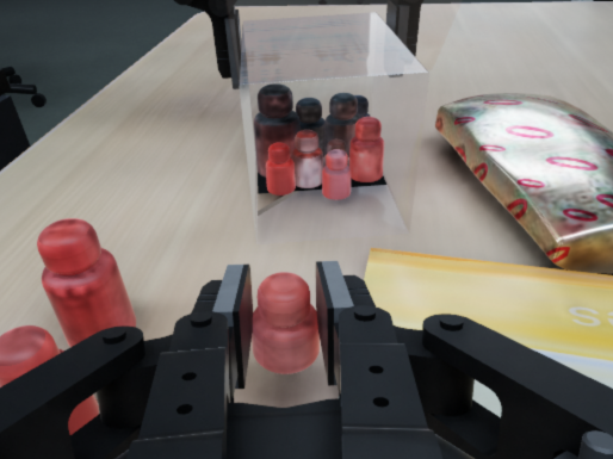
[INFO] the surface at 35,274 depth estimate: 24.0 cm
[INFO] the surface at 82,125 depth estimate: 38.7 cm
[INFO] the surface at 328,293 depth estimate: 12.9 cm
[INFO] the surface at 202,435 depth estimate: 6.5 cm
